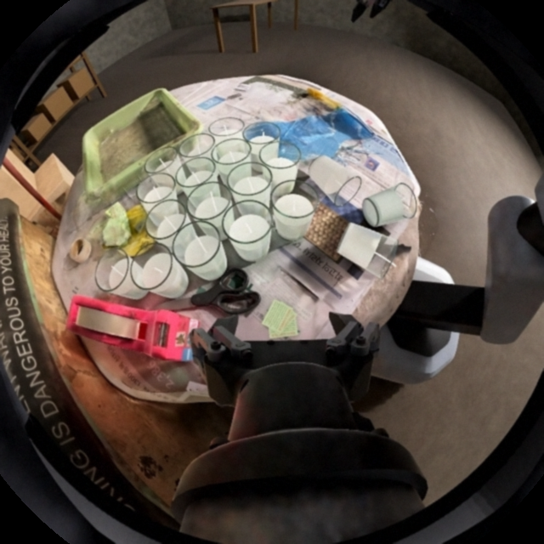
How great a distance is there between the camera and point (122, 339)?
0.273 meters

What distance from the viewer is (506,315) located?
1.098ft

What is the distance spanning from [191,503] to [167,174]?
16.31 inches

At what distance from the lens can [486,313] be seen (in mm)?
384

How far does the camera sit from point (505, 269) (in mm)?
249

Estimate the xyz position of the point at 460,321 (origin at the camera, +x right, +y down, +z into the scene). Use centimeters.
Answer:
(56.3, 14.9, 52.9)

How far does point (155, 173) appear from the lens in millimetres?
343

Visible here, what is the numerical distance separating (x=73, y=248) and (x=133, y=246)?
6.89 inches

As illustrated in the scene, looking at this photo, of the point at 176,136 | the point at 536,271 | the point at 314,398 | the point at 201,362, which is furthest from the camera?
the point at 176,136

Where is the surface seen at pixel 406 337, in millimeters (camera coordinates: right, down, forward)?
(471, 228, 703)

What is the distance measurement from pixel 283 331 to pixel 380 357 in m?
0.547

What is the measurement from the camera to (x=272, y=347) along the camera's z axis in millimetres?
131

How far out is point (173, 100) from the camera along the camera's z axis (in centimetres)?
46.3

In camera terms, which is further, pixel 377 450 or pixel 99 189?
pixel 99 189

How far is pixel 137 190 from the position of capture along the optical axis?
32.4 centimetres

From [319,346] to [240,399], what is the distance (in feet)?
0.208

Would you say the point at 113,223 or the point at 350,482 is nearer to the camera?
the point at 350,482
